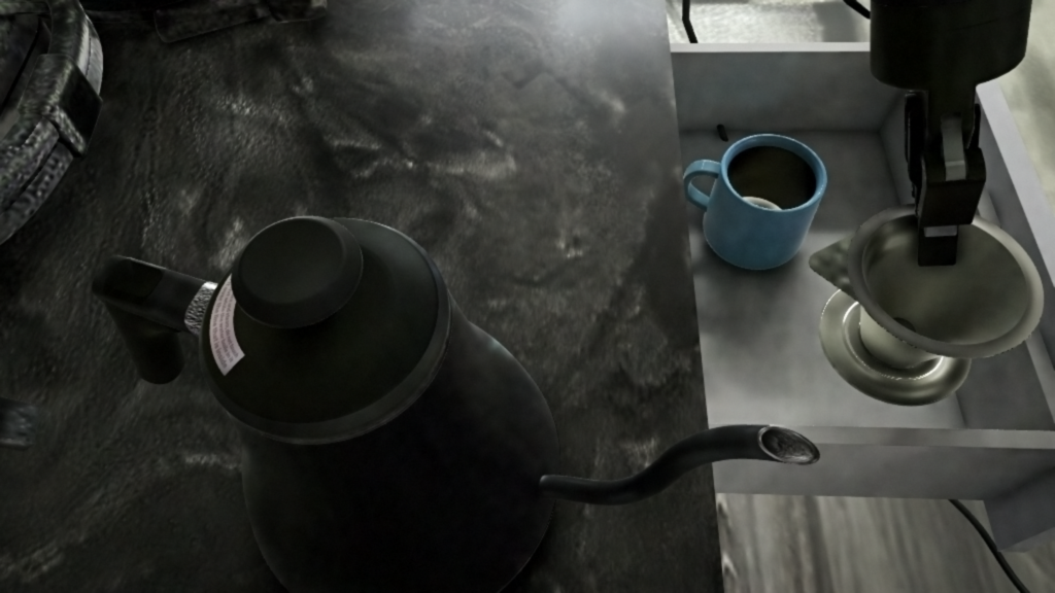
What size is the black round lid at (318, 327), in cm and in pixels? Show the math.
True size ~ 7.9 cm
Edges: (199, 327), (448, 327)
Size in the image = 448 - 199 = 249 px
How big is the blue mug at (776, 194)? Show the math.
True size ~ 10.6 cm
Edges: (703, 229), (826, 171)
Size in the image = sqrt((826 - 703)**2 + (229 - 171)**2) = 136 px
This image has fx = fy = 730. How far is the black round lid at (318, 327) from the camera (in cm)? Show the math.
Depth = focal length * true size / size in the image = 730 * 7.9 / 249 = 23.2 cm
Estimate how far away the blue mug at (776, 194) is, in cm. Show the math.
Depth = focal length * true size / size in the image = 730 * 10.6 / 136 = 56.9 cm
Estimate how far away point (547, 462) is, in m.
0.331
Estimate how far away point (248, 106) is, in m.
0.517
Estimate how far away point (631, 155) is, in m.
0.479
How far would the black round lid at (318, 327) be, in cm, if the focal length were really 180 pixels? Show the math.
Depth = focal length * true size / size in the image = 180 * 7.9 / 249 = 5.7 cm
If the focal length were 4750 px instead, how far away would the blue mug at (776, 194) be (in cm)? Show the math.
Depth = focal length * true size / size in the image = 4750 * 10.6 / 136 = 370.2 cm
